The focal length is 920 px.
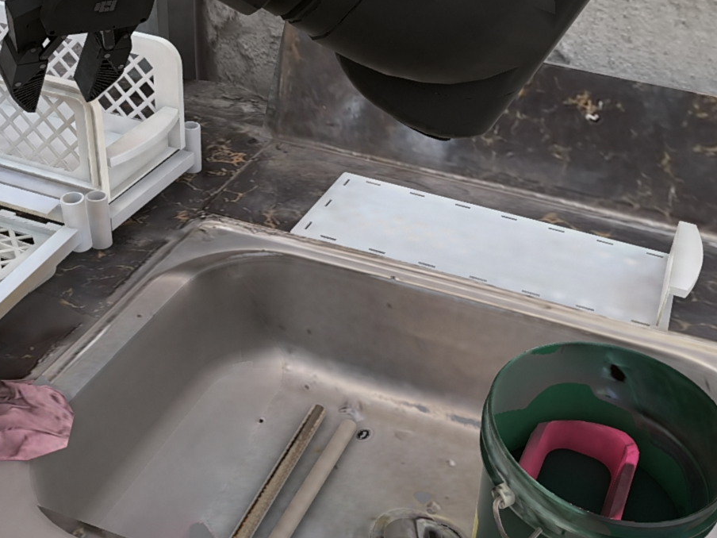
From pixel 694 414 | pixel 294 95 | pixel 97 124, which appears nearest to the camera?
pixel 694 414

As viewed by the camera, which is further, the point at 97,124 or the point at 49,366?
the point at 97,124

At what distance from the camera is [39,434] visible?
0.67 meters

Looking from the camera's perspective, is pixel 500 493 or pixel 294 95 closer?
pixel 500 493

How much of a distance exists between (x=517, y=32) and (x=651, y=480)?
0.48 meters

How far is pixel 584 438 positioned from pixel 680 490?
3.12 inches

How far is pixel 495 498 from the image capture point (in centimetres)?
58.8

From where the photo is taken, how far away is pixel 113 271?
0.85 m

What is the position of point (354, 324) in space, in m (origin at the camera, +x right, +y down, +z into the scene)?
(-0.004, 0.054, 0.903)

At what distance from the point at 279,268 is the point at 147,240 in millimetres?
129

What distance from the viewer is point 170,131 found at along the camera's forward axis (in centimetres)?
97.4

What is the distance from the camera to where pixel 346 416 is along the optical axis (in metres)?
0.91

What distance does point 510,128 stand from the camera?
99.6 centimetres

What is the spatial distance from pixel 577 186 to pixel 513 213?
0.08m

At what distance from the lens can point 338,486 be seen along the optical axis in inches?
33.14

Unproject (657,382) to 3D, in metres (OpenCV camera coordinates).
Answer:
(0.221, 0.084, 0.672)

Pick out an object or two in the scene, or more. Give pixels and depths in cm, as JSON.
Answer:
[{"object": "pink crumpled cloth", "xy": [18, 431], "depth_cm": 66.3}, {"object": "pink container", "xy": [609, 447], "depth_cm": 69.7}]

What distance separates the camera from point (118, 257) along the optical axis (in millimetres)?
872
